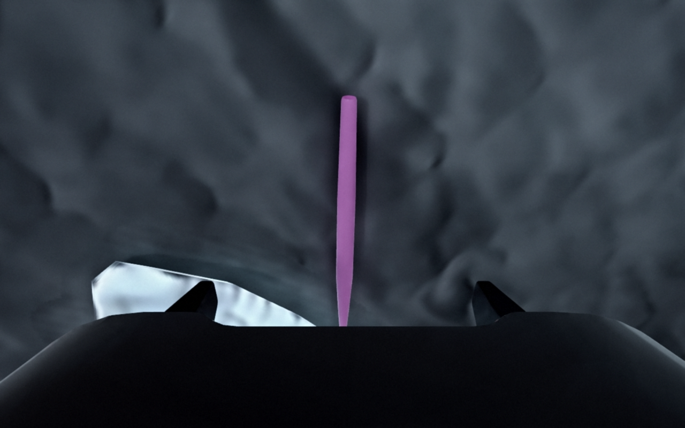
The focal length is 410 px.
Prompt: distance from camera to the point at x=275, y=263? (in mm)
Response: 193

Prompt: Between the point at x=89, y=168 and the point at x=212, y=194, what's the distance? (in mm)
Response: 49

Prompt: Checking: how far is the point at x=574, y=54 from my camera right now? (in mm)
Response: 143

